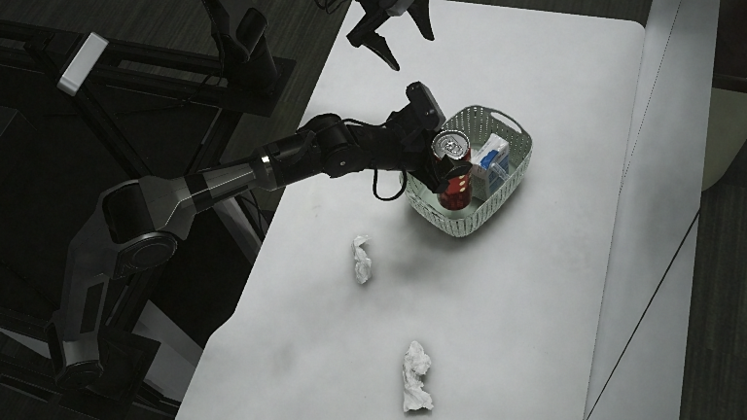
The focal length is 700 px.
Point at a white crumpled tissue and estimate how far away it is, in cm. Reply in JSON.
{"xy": [417, 358], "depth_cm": 104.9}
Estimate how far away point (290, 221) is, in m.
1.25
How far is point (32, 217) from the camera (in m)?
1.34
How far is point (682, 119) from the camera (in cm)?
60.0
